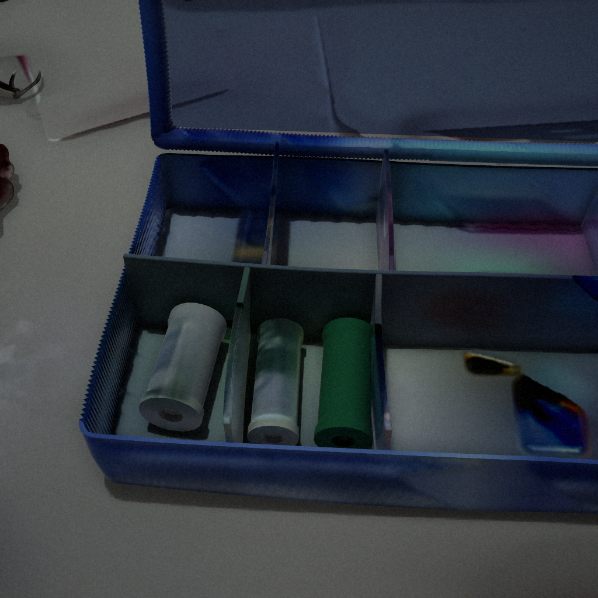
- How far from the camera would you say the spot at pixel (256, 350) is?
Options: 50 cm | 23 cm
- 23 cm
- What's the range from the camera to the thread spool at (160, 402)?
Options: 62 cm | 20 cm | 12 cm | 35 cm
- 20 cm
- In terms of distance to the camera, which is greater: the spot at pixel (455, 229) or the spot at pixel (548, 492)?
Options: the spot at pixel (548, 492) | the spot at pixel (455, 229)
- the spot at pixel (455, 229)
- How far away does the spot at pixel (298, 457) sit from the point where this was shot?
Options: 31 cm | 19 cm
- 19 cm
- Which one is farther, camera-wise: the spot at pixel (454, 474) or the spot at pixel (288, 332)?
Options: the spot at pixel (454, 474) | the spot at pixel (288, 332)
- the spot at pixel (288, 332)
